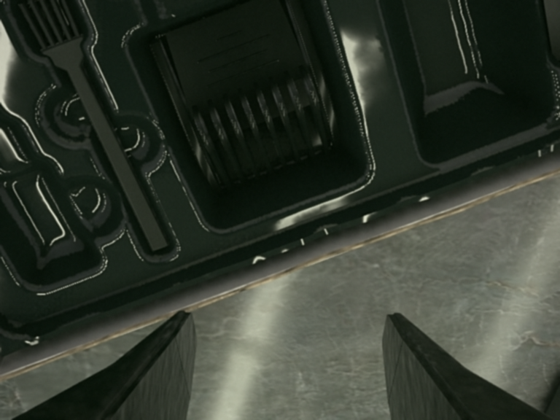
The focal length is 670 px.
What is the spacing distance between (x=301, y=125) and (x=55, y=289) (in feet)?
0.30

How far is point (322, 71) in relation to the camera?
202 millimetres

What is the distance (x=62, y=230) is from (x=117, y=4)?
75mm

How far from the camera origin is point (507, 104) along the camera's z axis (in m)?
0.22

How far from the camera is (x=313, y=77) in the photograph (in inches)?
8.01

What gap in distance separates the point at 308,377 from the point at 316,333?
0.02 meters

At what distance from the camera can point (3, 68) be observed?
0.586 feet

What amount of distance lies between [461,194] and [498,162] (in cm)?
1.5

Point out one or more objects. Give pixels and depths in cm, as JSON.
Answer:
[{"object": "small black cleaning brush", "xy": [128, 179], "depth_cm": 19.8}, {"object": "black comb attachment", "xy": [241, 53], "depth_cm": 19.9}]

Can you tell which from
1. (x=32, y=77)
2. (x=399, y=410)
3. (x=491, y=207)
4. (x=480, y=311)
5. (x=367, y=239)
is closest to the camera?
(x=399, y=410)

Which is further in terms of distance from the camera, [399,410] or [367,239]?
[367,239]

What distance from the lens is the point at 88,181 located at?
0.659 feet

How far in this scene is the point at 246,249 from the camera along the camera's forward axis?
20.8 cm

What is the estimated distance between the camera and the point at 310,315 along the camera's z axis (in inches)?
11.31

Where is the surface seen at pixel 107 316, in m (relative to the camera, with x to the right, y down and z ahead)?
(-0.053, 0.033, 0.207)

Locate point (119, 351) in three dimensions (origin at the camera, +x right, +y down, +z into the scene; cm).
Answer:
(-6.8, 6.0, 28.1)

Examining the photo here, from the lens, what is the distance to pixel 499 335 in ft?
1.00

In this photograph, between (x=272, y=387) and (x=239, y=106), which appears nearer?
(x=239, y=106)
